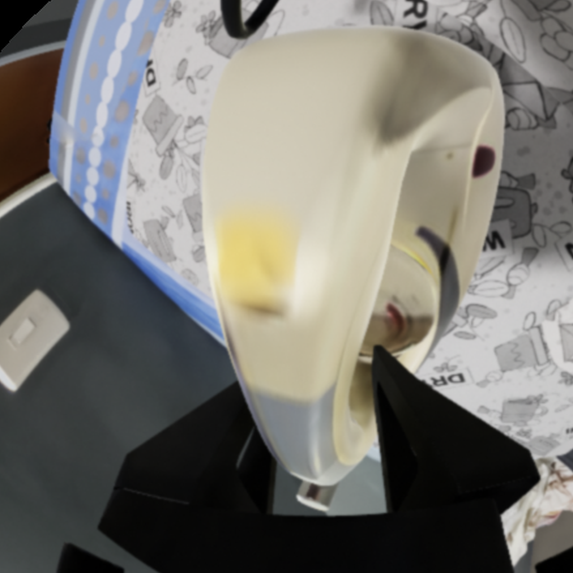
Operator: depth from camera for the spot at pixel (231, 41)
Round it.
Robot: Around 16 centimetres
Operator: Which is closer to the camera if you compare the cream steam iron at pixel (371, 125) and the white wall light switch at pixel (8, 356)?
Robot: The cream steam iron
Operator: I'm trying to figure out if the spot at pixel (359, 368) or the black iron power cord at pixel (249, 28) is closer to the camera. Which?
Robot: The black iron power cord at pixel (249, 28)
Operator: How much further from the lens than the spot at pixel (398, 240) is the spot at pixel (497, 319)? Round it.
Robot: Around 9 centimetres
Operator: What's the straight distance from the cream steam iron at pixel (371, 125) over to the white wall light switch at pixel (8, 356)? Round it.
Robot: Around 40 centimetres
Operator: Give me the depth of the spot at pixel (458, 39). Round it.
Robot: Around 11 centimetres
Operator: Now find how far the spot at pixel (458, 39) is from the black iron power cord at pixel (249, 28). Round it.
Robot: Around 12 centimetres
